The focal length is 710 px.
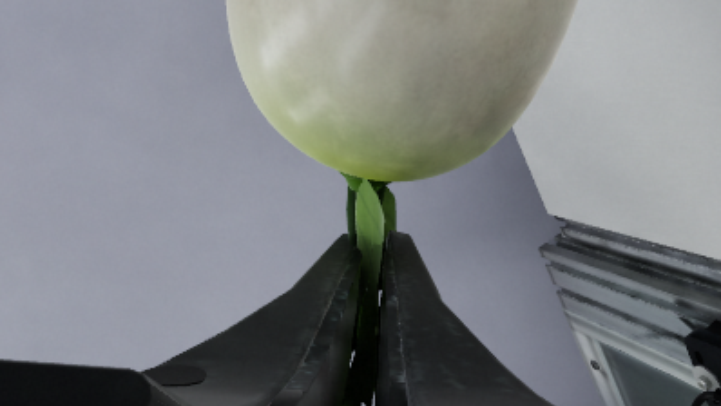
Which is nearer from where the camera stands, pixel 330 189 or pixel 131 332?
pixel 131 332

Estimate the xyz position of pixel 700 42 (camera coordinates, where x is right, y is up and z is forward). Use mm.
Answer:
(176, 83, 351)

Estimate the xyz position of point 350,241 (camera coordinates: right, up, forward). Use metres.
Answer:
(-0.002, -0.007, 0.134)

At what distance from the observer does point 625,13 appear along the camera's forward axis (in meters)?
0.389

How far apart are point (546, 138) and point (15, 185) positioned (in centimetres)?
37.6

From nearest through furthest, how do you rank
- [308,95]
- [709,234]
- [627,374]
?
[308,95] < [709,234] < [627,374]

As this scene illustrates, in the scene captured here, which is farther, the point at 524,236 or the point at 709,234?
the point at 524,236

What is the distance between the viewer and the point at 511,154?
0.634m

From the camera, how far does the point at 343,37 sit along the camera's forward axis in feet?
0.327

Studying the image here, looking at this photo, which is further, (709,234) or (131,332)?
(131,332)

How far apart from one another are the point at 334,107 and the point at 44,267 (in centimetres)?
46.7

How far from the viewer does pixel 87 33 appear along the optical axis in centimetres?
50.7

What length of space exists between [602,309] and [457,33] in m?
0.559

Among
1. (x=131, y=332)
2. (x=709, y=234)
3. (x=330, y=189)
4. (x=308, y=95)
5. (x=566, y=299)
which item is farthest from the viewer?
(x=566, y=299)

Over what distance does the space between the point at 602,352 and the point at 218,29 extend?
0.434m

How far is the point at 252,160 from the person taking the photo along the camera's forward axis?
0.557 metres

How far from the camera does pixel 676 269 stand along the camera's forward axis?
1.654 feet

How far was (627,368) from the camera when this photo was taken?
2.013 feet

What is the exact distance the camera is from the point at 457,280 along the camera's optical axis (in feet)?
2.075

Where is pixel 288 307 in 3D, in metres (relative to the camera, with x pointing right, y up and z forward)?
(-0.010, -0.014, 0.100)

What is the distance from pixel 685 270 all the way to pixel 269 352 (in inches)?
18.86

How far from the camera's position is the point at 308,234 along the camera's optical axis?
58.0 cm

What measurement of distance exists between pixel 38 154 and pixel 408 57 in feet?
1.526
